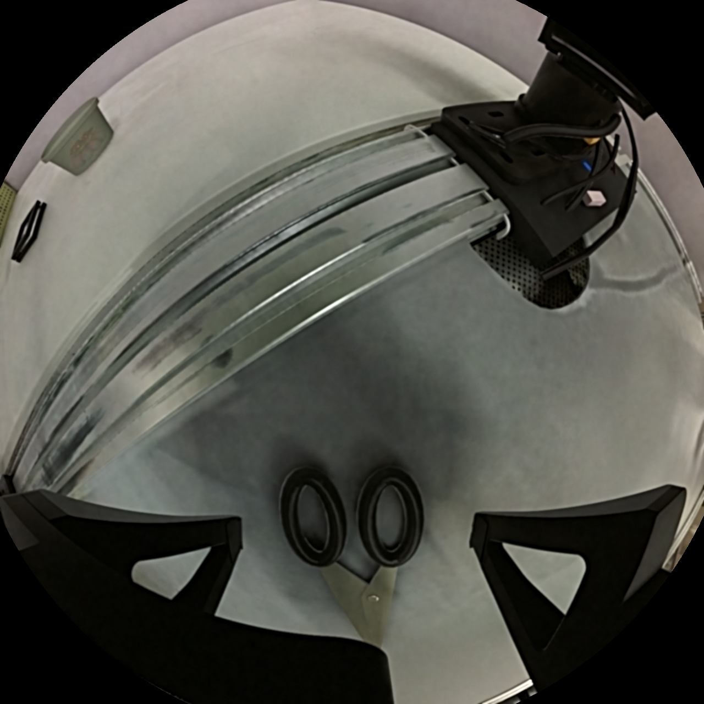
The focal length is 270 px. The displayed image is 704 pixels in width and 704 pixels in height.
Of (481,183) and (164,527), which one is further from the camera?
(481,183)

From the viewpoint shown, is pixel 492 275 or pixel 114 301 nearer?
pixel 492 275

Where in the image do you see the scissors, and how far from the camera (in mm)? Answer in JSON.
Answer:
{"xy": [358, 602], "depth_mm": 99}

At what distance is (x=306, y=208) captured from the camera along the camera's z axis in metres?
0.120

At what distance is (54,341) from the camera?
13.5 cm

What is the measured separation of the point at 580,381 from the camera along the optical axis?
11.2 centimetres

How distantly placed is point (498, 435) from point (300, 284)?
120 millimetres

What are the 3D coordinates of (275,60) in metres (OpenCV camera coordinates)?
(-0.086, -0.327, 0.162)

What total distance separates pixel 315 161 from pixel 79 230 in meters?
0.246

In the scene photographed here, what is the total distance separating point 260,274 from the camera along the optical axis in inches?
4.61

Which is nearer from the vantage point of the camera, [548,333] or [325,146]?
[548,333]

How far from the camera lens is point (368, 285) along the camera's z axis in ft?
0.379

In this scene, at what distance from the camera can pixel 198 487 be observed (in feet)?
0.365

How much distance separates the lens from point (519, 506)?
10.6 cm

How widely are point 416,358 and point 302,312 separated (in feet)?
0.177

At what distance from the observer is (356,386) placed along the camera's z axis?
115 mm

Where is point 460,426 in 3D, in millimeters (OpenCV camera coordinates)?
(49, 34, 112)

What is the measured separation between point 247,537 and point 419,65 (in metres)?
0.414
